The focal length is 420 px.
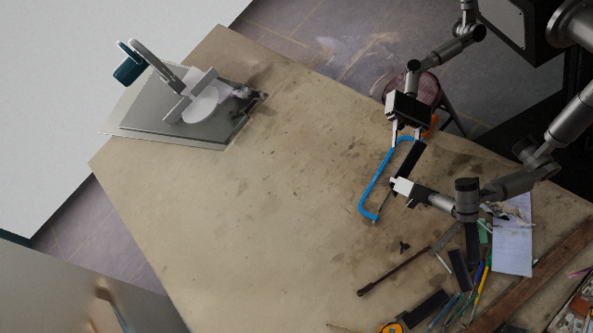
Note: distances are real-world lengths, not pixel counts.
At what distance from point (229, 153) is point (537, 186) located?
132.2cm

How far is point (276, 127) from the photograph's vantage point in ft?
6.531

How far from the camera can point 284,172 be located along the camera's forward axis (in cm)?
182.9

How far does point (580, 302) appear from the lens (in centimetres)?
111.1

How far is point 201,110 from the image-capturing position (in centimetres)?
223.8

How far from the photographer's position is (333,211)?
162.2 cm

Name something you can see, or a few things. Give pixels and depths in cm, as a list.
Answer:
- white notepad [512,254]: 124.1 cm
- black metal bar [405,168]: 129.3 cm
- long wooden batten [560,258]: 118.9 cm
- blue hacksaw [378,172]: 160.3 cm

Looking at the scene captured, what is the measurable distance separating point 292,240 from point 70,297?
112.8cm

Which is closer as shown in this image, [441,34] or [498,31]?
[498,31]

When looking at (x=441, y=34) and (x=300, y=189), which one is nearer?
(x=300, y=189)

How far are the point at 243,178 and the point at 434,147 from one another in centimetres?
85.4

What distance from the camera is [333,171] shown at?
171.4 cm

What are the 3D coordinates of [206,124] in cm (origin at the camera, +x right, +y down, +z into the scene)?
(-47.3, -22.1, 218.5)

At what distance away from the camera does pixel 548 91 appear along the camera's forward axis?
2.336 meters

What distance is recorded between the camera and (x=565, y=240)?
1.205m

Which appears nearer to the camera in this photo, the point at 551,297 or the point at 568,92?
the point at 551,297

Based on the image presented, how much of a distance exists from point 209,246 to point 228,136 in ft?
1.820

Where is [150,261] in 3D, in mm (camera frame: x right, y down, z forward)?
(-677, 441, 1937)
